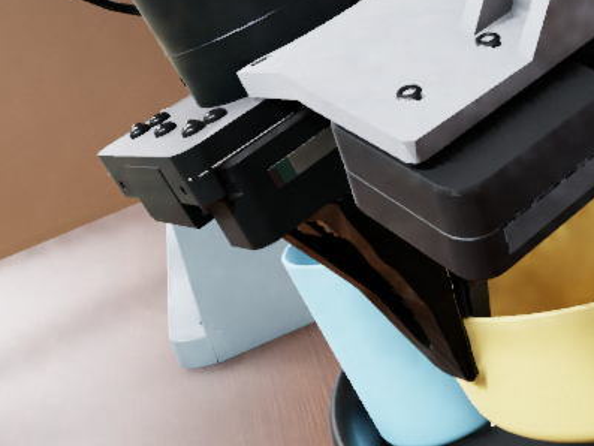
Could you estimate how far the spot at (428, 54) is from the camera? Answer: ~20.8cm
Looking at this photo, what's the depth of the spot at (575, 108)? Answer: ~19.5cm
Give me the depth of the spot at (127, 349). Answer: ~71.7cm
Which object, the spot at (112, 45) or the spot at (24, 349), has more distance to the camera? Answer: The spot at (112, 45)
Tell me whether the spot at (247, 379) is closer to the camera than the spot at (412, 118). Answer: No
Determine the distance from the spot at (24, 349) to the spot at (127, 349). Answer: ~14.2cm
